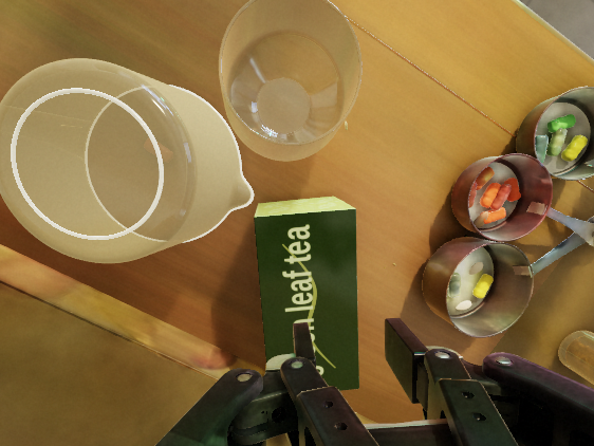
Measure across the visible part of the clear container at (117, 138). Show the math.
Actual size ≈ 14.1 cm
Edges: (1, 194), (220, 116)
Size in the image = √((220 - 1)² + (194 - 116)²) = 232 px
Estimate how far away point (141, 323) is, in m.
0.303
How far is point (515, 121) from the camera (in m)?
0.298
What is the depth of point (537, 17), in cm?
28.0
